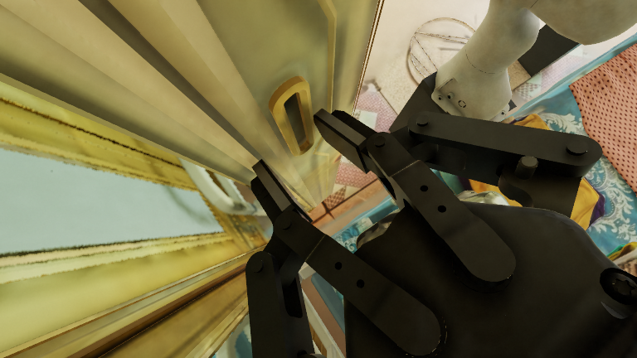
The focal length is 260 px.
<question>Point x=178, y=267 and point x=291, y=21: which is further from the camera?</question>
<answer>point x=178, y=267</answer>
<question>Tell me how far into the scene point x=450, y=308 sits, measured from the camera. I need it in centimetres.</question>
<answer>7.4</answer>
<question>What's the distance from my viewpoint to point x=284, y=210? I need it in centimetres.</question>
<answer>11.3</answer>
